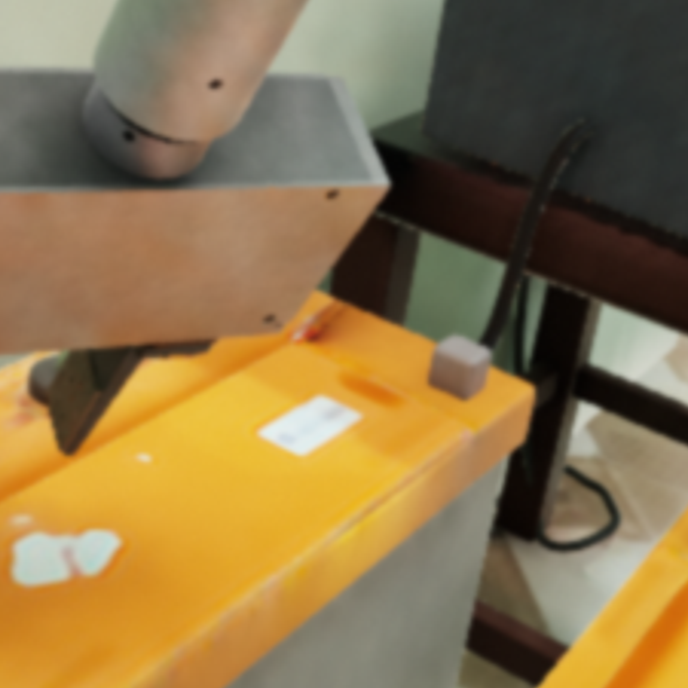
the point at column 282, row 481 vs the black cable at column 530, row 221 nearer:
The point at column 282, row 481.
the point at column 169, row 191 vs the point at column 677, row 481 nearer:
The point at column 169, row 191.
the point at column 200, row 402 vs the point at column 386, row 133 nearer:
The point at column 200, row 402.
